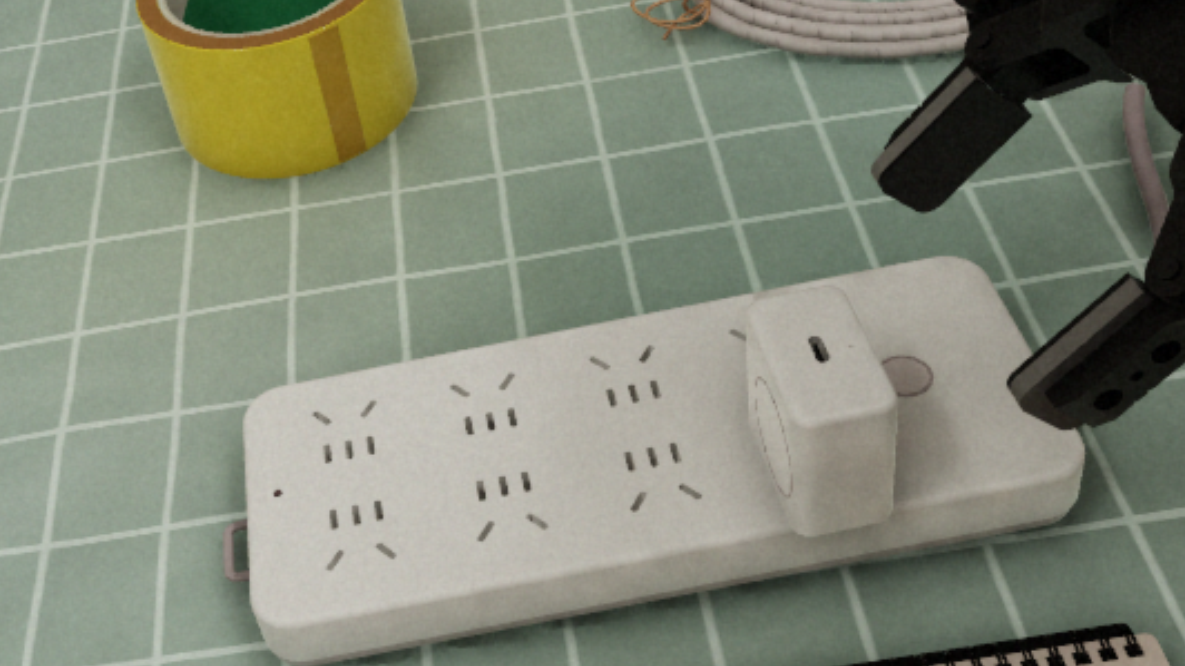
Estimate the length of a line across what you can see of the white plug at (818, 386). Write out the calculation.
Real size ≈ 6.2 cm
Opposite edges: (798, 292), (848, 527)
Size in the image = √((848 − 798)² + (527 − 292)²) = 240 px
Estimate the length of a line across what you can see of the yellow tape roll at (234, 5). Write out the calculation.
Real size ≈ 9.5 cm
Opposite edges: (160, 82), (400, 2)
Size in the image = √((400 − 160)² + (82 − 2)²) = 253 px
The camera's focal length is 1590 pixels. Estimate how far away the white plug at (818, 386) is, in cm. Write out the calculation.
Depth = focal length × real size ÷ size in the image = 1590 × 6.2 ÷ 240 = 41.1 cm
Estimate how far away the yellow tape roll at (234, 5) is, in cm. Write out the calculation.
Depth = focal length × real size ÷ size in the image = 1590 × 9.5 ÷ 253 = 59.7 cm
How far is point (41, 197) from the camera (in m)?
0.625
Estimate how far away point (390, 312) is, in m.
0.542
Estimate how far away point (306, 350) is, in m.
0.536
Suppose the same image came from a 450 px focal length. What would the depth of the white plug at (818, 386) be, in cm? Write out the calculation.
Depth = focal length × real size ÷ size in the image = 450 × 6.2 ÷ 240 = 11.6 cm
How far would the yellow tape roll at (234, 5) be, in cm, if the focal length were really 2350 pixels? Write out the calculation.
Depth = focal length × real size ÷ size in the image = 2350 × 9.5 ÷ 253 = 88.2 cm
